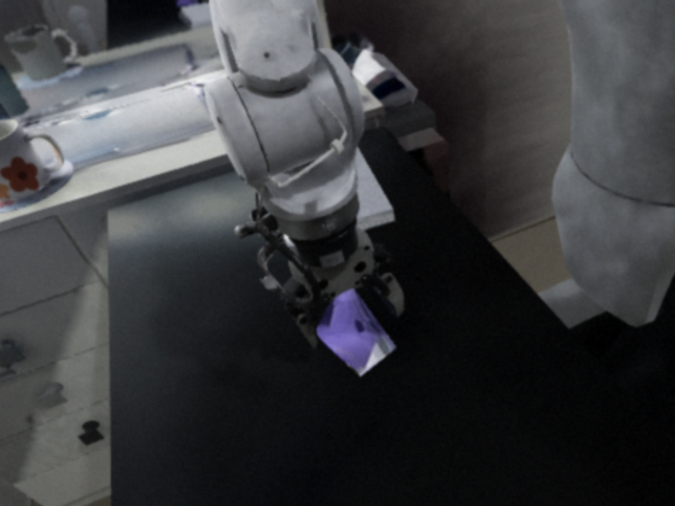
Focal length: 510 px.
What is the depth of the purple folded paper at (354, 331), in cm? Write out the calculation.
True size ≈ 5.9 cm
Endpoints: (332, 349), (373, 316)
Size in pixels = √((373 - 332)² + (349 - 316)²) = 53 px
Depth = focal length × true size / size in pixels = 510 × 5.9 / 53 = 56.8 cm
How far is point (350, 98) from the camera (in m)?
0.363
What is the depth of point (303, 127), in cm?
35.5
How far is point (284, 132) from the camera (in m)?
0.351
